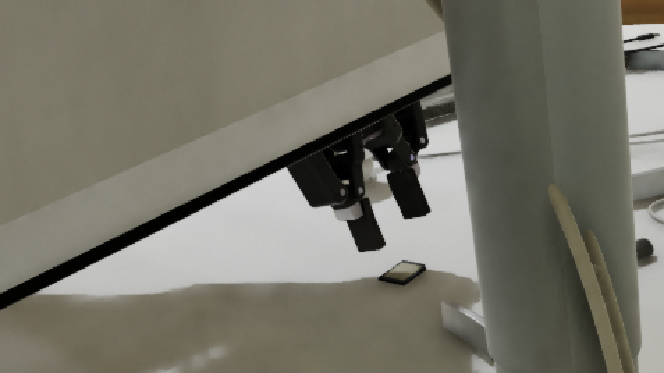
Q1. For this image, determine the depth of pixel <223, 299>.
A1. 72.8 cm

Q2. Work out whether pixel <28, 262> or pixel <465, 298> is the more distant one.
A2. Pixel <465, 298>

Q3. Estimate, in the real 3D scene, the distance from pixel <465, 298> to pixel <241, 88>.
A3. 38.1 cm

